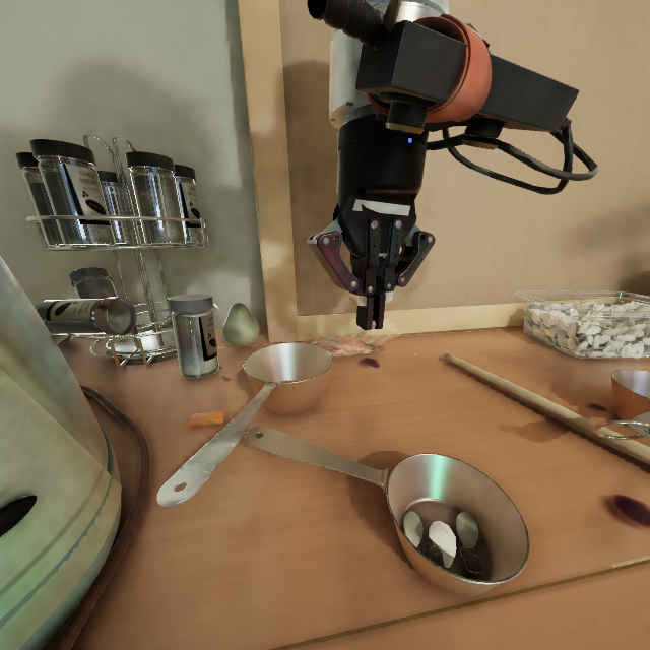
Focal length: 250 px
The distance between the lens and the pear at 237,331 is 346 millimetres.
Of the two, the spot at 333,20 and the spot at 174,103, the one nearest the camera is the spot at 333,20.
The jar at 203,343 sits 281 millimetres from the camera.
Of the spot at 81,485 and the spot at 557,231, the camera is farther from the spot at 557,231.
Of the two, the spot at 409,190 and the spot at 544,645, the one nearest the camera is the spot at 544,645.
The distance between the lens and the spot at 5,564 is 81 millimetres.
